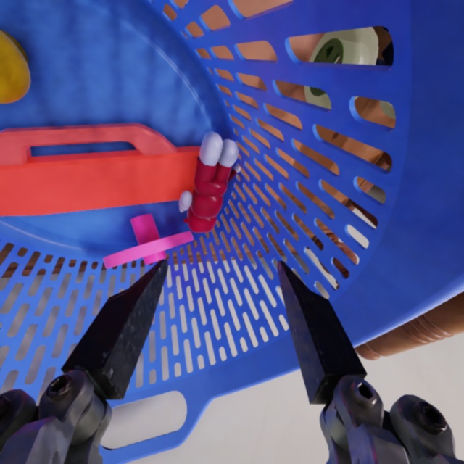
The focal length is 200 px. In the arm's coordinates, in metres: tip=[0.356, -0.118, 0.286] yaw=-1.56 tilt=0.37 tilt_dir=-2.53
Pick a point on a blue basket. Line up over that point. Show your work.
Blue basket: at (165, 76)
Going straight down, the gripper lands at: (191, 124)
Error right in the picture: about -0.020 m
Error up in the picture: about 0.049 m
Picture right, in the arm's axes = (cos(yaw), sin(yaw)) = (cos(-1.56), sin(-1.56)) = (0.011, -1.000)
Picture up, in the arm's axes = (-sin(yaw), cos(yaw)) = (1.000, 0.011)
Move = error right * picture right + error up * picture up = -0.020 * (0.011, -1.000) + 0.049 * (1.000, 0.011) = (0.049, 0.021) m
New position = tip + move = (0.356, -0.118) + (0.049, 0.021) = (0.405, -0.097) m
Length of the move = sqrt(0.049^2 + 0.021^2) = 0.053 m
Lined up before moving (within 0.02 m)? 0.053 >= 0.02, so no
